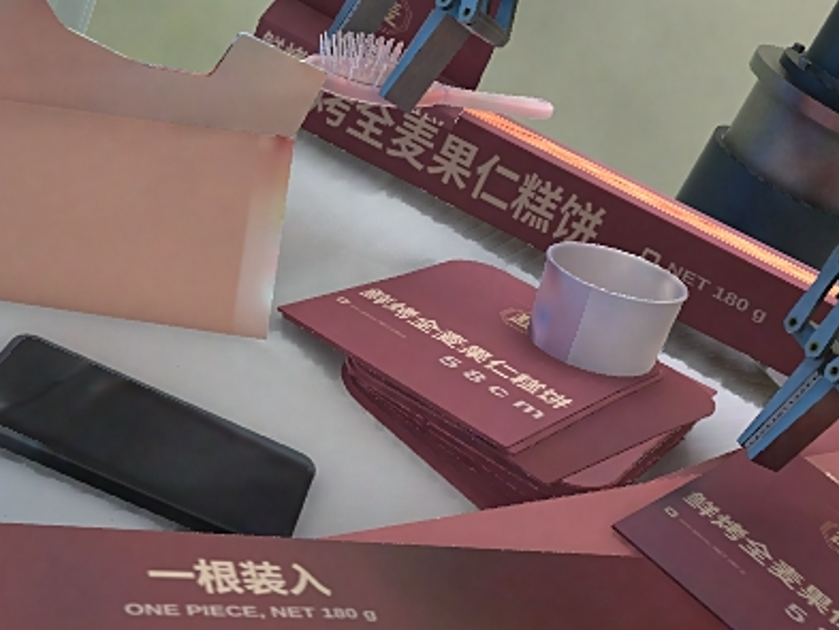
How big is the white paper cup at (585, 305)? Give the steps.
Physical span ≈ 8.0 cm
Opposite edges: (536, 293), (669, 327)
Apparent span = √((669 − 536)² + (327 − 293)²) = 137 px
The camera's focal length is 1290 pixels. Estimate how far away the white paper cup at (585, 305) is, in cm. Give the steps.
Depth = focal length × physical span / apparent span = 1290 × 8.0 / 137 = 75.3 cm
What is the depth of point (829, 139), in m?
1.058
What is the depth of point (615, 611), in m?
0.554
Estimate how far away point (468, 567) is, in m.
0.535
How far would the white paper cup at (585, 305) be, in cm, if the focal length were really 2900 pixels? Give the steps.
Depth = focal length × physical span / apparent span = 2900 × 8.0 / 137 = 169.3 cm
